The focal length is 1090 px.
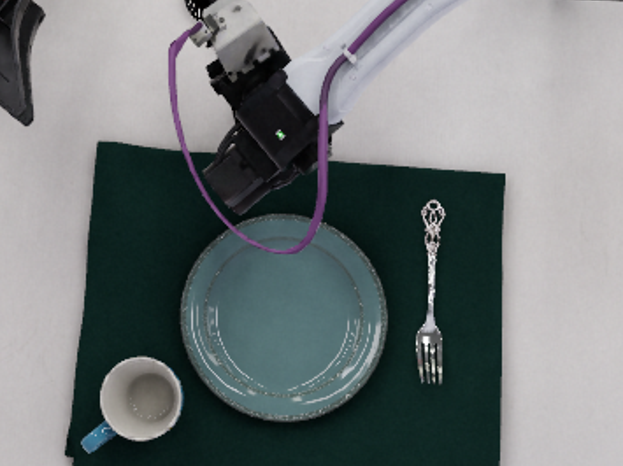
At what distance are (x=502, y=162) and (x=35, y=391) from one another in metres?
0.580

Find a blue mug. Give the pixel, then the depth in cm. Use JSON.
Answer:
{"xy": [130, 409], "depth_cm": 119.0}

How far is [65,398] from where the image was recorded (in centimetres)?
120.3

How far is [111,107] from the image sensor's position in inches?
49.25

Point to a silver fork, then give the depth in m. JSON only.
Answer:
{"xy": [429, 330], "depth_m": 1.222}

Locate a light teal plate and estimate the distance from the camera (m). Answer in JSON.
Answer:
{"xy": [255, 363], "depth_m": 1.203}

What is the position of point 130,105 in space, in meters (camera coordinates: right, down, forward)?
(-0.209, -0.147, 1.252)

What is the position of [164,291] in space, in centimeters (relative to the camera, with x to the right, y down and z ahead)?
(-16.4, 6.6, 121.8)

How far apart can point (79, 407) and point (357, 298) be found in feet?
1.061

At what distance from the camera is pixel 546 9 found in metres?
1.286

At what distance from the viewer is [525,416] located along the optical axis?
4.005 feet

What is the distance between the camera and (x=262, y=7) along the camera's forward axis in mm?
1275

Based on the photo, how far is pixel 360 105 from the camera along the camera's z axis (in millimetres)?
1262

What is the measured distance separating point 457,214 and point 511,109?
5.46 inches

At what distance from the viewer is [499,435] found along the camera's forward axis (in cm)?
119.9

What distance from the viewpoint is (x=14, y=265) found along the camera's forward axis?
1221mm
